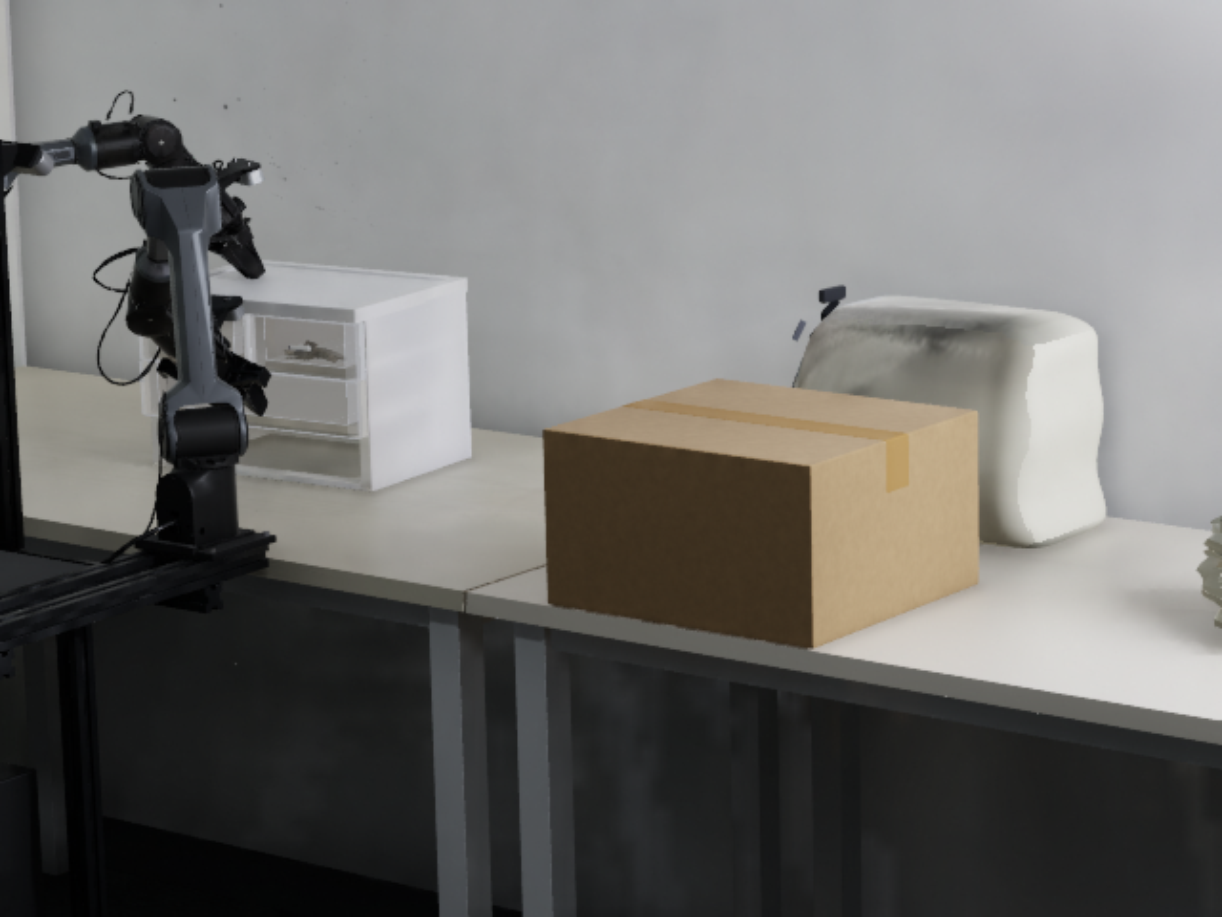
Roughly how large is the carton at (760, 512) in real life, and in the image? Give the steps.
True size: about 49.1 cm
Edges: (544, 486), (979, 540)
Size in pixels = sqrt((979 - 544)^2 + (540 - 486)^2) = 438 px
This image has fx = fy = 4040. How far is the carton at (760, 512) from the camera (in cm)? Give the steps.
Depth = focal length * true size / size in pixels = 4040 * 49.1 / 438 = 452.9 cm
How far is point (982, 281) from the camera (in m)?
4.895
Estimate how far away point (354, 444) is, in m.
5.350
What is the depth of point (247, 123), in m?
5.580
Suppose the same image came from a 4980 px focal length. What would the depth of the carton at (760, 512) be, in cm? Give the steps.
Depth = focal length * true size / size in pixels = 4980 * 49.1 / 438 = 558.3 cm
